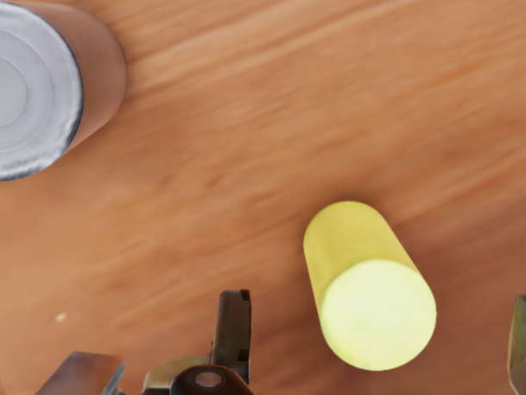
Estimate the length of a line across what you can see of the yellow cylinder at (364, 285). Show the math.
Real span: about 2.9 cm
Edges: (318, 316), (408, 256)
Span in pixels = sqrt((408 - 318)^2 + (316 - 256)^2) = 108 px
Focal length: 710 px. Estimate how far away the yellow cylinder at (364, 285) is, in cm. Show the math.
Distance from the camera = focal length * real span / span in pixels = 710 * 2.9 / 108 = 19.1 cm
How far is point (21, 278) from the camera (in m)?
0.24
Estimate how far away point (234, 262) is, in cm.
23.9
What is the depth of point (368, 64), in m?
0.23
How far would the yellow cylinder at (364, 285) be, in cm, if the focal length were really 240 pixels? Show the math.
Distance from the camera = focal length * real span / span in pixels = 240 * 2.9 / 108 = 6.4 cm
